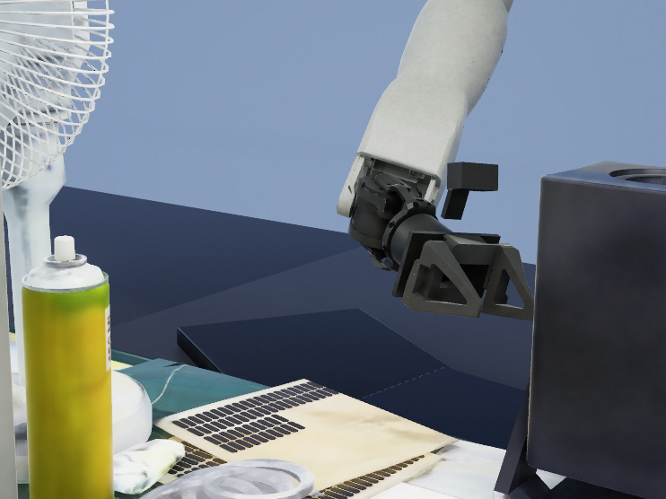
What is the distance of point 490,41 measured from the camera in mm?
1305

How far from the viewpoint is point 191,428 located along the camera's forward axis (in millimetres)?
1063

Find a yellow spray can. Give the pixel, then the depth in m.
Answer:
(54, 343), 0.860 m

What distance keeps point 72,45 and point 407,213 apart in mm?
398

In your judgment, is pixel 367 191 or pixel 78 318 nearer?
pixel 78 318

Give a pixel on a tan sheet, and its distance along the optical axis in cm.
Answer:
[221, 428], 106.4 cm

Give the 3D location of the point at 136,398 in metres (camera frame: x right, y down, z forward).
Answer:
(-0.171, 0.130, 1.039)

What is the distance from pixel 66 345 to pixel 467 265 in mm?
413

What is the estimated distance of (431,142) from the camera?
3.959ft

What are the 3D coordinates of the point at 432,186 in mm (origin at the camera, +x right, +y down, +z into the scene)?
(101, -64, 1197)

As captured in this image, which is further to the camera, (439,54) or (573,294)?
(439,54)

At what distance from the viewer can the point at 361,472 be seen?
97.3cm

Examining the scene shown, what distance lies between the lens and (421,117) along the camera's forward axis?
48.07 inches

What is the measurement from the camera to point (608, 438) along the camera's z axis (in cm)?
85.2

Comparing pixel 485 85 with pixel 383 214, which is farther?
pixel 485 85

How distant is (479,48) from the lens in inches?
50.77

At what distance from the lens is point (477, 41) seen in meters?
1.29

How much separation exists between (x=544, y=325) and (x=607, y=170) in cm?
13.0

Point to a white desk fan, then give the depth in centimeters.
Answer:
[42,25], 80.5 centimeters

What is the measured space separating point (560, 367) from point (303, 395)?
0.35 meters

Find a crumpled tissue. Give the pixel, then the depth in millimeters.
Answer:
[135, 473], 950 millimeters
